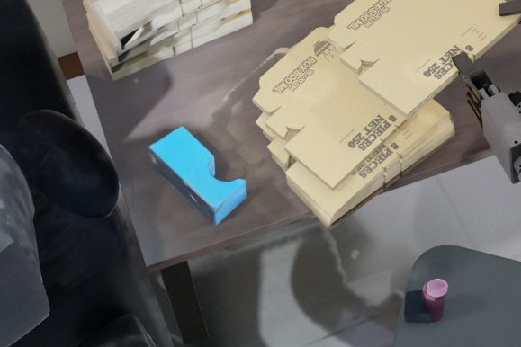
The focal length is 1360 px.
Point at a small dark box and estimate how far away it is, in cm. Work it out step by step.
Location: (414, 301)
Endpoints: (417, 290), (417, 322)
Span in pixels = 322 − 290 = 32 px
Physical span ≈ 5.6 cm
Distance = focal length × physical span ÷ span in pixels = 1360 × 5.6 ÷ 32 = 238.0 cm
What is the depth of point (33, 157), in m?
2.132
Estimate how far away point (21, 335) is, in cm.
203.5
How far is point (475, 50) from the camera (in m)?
2.087
